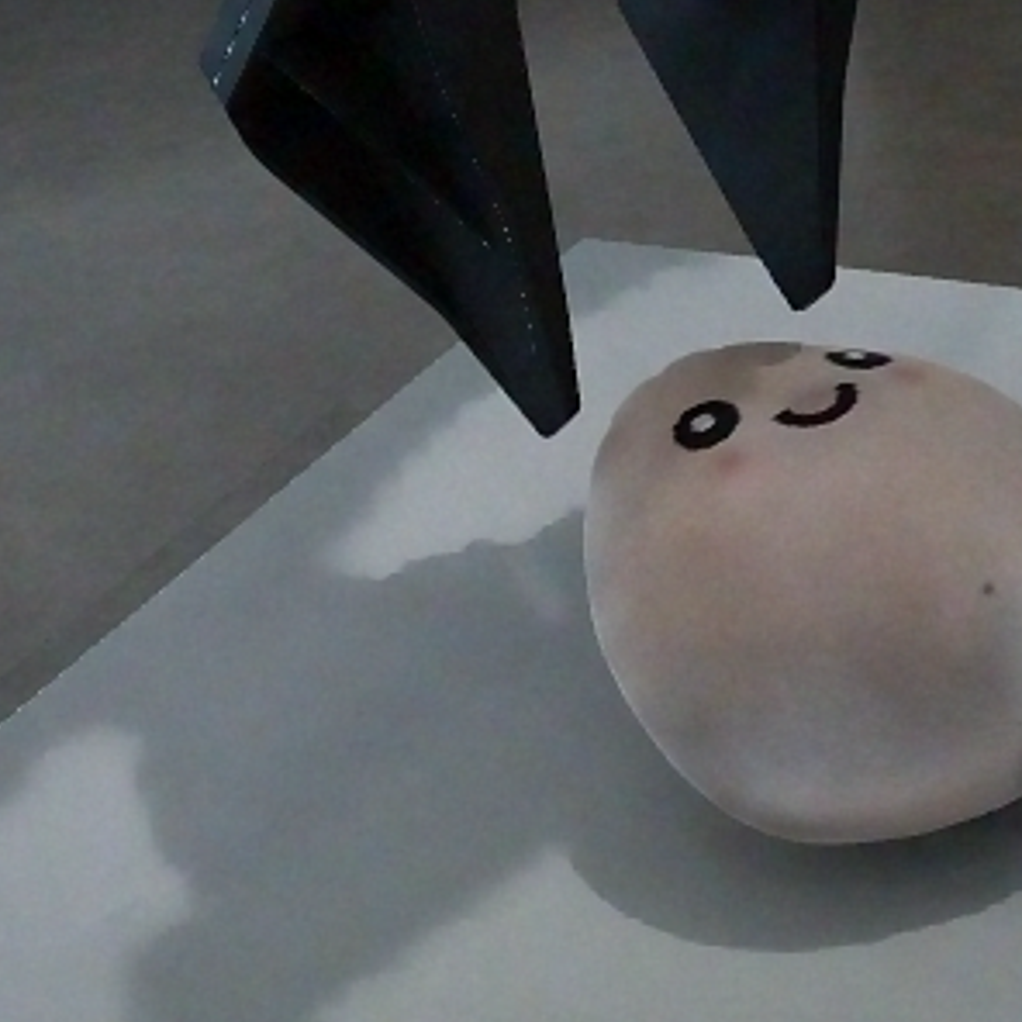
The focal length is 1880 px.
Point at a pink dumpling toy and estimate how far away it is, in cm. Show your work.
Pixel: (885, 543)
Edges: (863, 348), (863, 842)
Apparent size = 842 − 348 = 494 px
Physical size ≈ 8.2 cm
Distance = focal length × physical size ÷ apparent size = 1880 × 8.2 ÷ 494 = 31.2 cm
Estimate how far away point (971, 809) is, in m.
0.302
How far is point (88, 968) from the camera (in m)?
0.334
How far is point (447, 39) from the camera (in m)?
0.272
